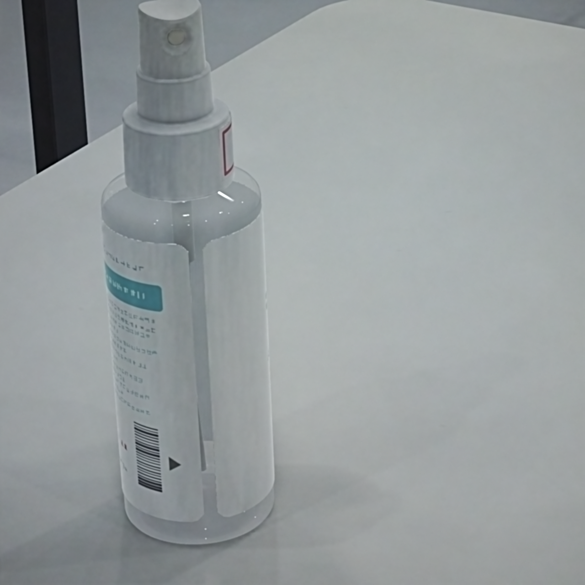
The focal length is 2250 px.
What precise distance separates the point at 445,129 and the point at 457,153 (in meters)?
0.02

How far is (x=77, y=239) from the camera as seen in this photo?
73.2cm

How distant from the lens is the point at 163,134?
525 mm

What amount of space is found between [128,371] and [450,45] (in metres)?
0.36

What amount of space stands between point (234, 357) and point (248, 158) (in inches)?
9.61

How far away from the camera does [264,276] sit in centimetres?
55.3

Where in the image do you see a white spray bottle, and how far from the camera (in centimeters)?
[161, 249], 53.1 centimeters

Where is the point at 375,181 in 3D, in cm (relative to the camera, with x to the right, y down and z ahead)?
(2.8, -3.8, 76.4)

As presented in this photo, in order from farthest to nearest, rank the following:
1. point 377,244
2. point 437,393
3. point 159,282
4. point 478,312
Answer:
point 377,244 > point 478,312 > point 437,393 > point 159,282

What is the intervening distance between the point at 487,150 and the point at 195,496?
0.853 ft

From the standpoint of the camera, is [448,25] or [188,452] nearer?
[188,452]

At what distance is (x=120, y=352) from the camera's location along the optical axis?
554 millimetres

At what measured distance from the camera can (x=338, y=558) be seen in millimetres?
563

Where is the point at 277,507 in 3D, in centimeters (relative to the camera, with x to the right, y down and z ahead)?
(-0.4, 5.6, 58.5)

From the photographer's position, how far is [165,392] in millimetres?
550

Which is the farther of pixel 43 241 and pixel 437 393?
pixel 43 241

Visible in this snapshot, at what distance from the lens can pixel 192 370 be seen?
0.55m

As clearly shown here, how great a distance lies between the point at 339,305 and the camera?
2.246 feet
